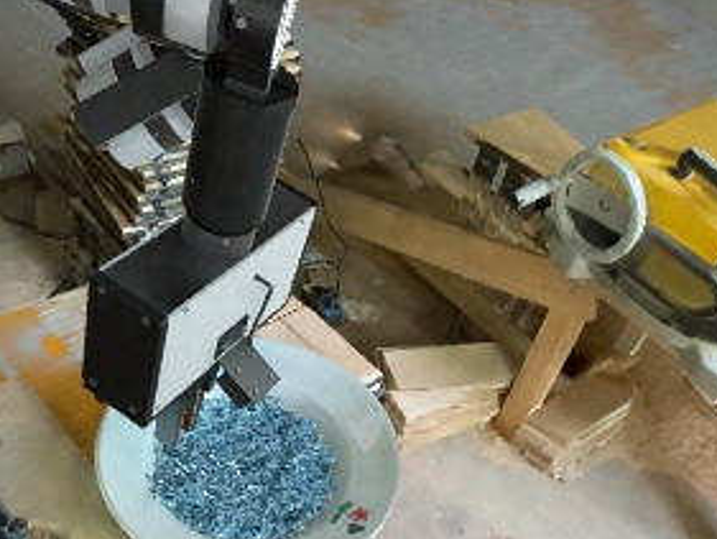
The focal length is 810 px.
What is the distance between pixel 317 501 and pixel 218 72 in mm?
322

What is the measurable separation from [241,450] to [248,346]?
14.6cm

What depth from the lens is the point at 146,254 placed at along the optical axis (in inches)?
15.97

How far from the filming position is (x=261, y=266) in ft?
1.472

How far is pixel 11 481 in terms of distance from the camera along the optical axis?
538mm

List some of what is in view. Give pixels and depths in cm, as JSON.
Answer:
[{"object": "white bowl", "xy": [340, 399], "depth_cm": 62.5}]

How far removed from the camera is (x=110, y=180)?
4.963 ft

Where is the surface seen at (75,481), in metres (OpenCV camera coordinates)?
(-0.198, 0.148, 0.547)

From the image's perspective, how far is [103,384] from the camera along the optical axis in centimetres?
42.3

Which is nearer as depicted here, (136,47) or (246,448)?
(246,448)

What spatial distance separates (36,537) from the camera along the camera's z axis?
517 millimetres

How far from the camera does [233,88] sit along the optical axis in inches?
14.17

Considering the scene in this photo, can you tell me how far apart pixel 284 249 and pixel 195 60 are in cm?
11.4

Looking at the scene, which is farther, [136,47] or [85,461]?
[136,47]

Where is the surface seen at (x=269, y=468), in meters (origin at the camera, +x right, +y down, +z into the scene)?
(-0.067, 0.148, 0.581)

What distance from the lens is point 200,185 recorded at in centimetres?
39.0

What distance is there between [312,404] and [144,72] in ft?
0.910

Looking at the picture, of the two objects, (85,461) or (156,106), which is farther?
(156,106)
